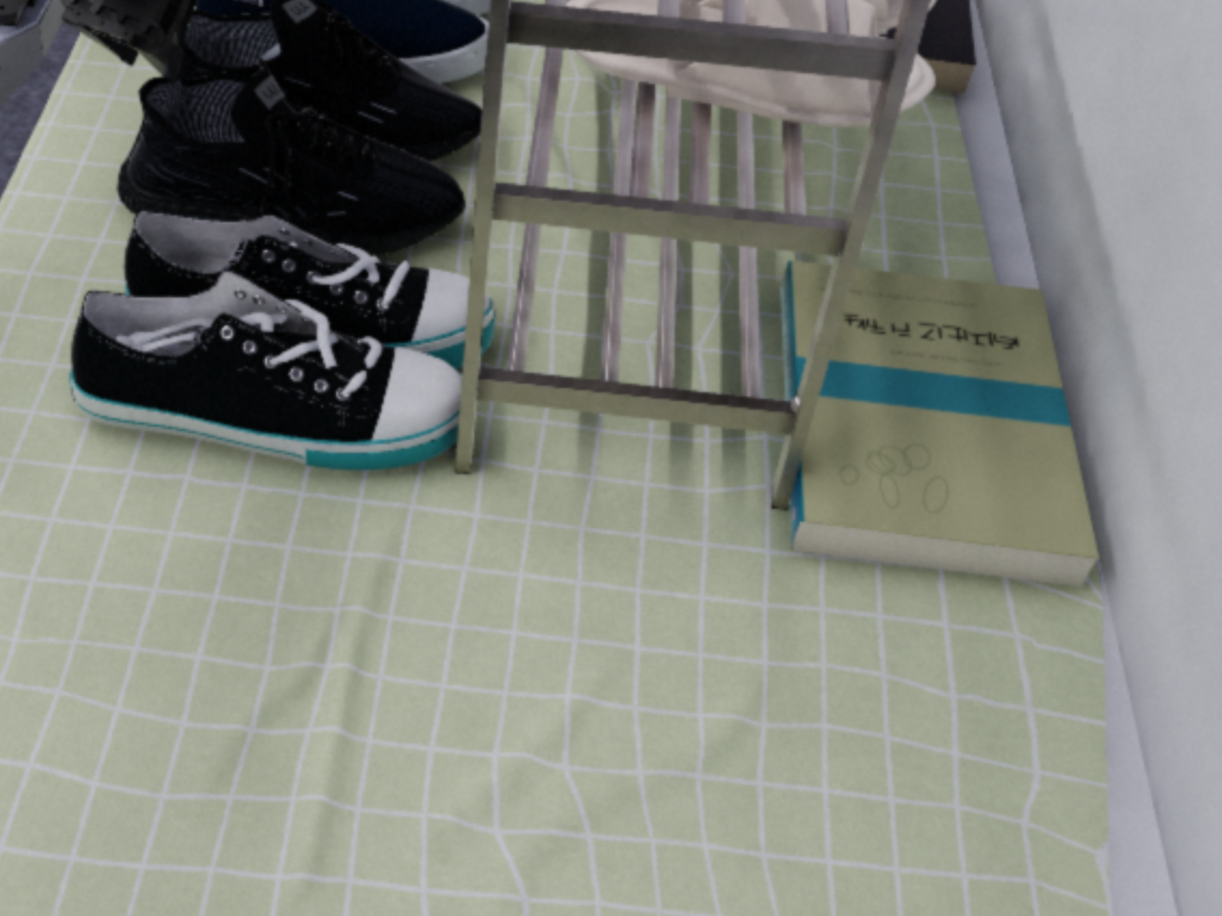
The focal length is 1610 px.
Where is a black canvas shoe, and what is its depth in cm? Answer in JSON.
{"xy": [259, 354], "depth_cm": 106.9}
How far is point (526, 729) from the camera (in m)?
0.946
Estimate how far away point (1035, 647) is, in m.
1.003
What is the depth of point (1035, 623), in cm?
101.6
